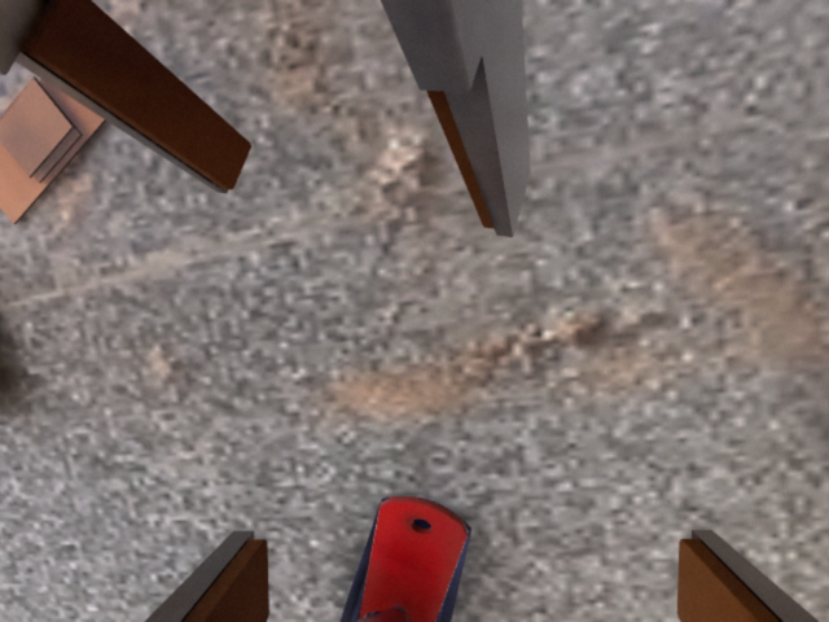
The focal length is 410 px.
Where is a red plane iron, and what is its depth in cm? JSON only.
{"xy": [409, 559], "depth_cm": 14.7}
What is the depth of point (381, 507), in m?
0.138
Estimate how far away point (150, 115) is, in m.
0.091
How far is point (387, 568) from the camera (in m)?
0.153
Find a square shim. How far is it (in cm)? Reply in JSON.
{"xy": [39, 131], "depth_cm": 16.9}
